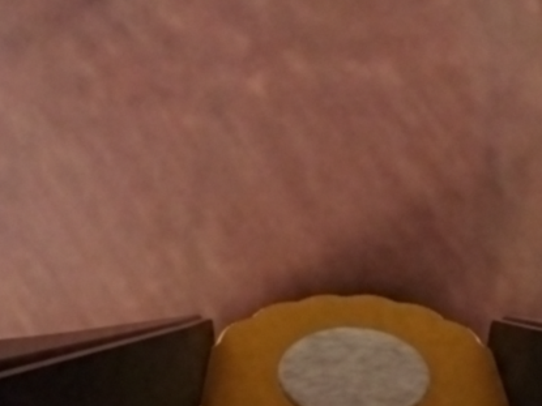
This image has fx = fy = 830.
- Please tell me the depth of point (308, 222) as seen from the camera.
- Looks like 11.2 centimetres.
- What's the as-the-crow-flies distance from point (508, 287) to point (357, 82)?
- The distance is about 3.4 centimetres.
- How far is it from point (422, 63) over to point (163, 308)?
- I get 4.8 centimetres.
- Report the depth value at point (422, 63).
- 10.9 centimetres from the camera.
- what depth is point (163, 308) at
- 11.4 centimetres.
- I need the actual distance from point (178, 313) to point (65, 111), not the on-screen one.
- It comes to 3.1 centimetres.
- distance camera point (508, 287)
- Depth: 11.1 centimetres.
